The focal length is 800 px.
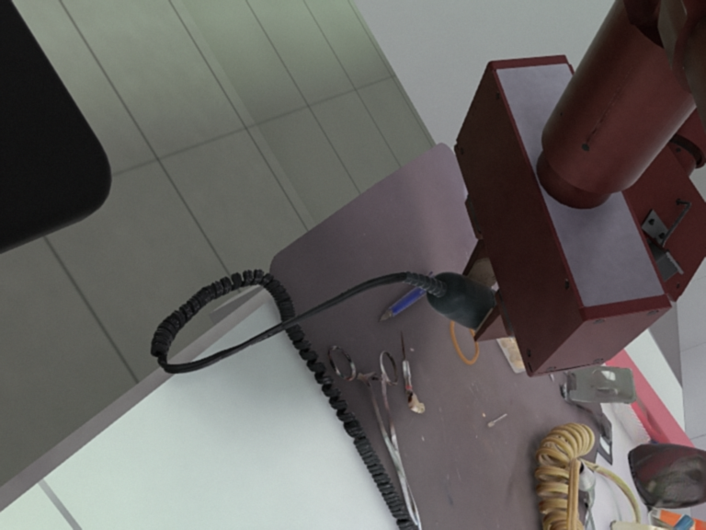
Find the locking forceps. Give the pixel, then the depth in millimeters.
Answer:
[398, 464], 554 millimeters

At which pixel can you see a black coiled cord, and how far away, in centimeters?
(284, 305), 51.9 centimeters

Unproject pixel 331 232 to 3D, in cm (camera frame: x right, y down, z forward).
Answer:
(-1.7, -2.6, 62.9)

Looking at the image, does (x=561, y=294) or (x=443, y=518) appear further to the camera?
(x=443, y=518)

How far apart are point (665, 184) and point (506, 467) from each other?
0.912 ft

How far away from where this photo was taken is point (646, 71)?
27.7 centimetres

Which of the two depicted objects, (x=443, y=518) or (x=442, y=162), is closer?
(x=443, y=518)

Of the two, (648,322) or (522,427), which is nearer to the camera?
(648,322)

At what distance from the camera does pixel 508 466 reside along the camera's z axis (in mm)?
701

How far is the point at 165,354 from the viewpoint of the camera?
1.448 feet

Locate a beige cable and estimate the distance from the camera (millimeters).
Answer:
(635,509), 877 millimeters

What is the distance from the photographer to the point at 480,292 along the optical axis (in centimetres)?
47.1

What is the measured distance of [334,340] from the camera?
1.853ft

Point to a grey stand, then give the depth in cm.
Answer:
(615, 386), 89.9 cm

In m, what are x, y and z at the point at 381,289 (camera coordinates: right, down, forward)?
(0.024, 0.020, 0.656)

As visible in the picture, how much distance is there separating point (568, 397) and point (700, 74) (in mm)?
727

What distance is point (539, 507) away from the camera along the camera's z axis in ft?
2.347

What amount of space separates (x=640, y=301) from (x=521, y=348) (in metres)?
0.075

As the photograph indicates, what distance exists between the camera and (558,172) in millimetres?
341

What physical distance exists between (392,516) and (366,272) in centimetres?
19.9

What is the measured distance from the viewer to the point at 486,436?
69.3 centimetres
